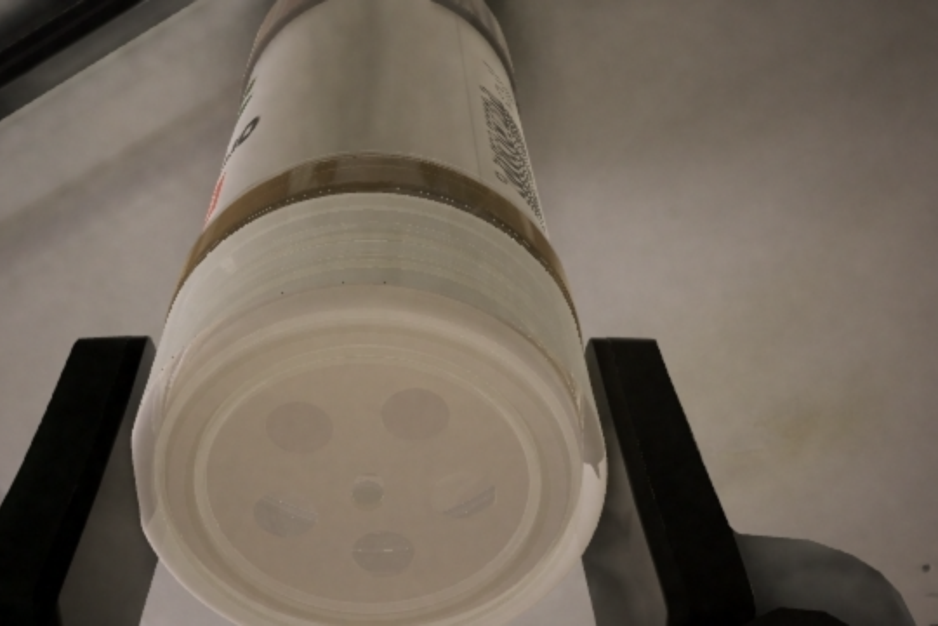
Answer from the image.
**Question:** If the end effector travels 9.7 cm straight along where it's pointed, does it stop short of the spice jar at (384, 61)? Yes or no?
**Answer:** no

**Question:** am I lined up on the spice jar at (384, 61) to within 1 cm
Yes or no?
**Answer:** no

